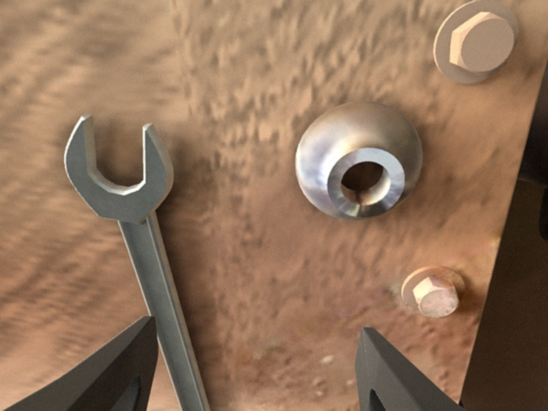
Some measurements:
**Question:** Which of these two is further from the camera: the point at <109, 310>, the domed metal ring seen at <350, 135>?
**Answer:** point at <109, 310>

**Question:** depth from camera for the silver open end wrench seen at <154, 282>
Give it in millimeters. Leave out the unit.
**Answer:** 163

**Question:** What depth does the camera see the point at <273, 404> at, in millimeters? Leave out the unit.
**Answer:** 204

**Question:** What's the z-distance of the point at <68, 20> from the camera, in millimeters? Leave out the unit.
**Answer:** 125

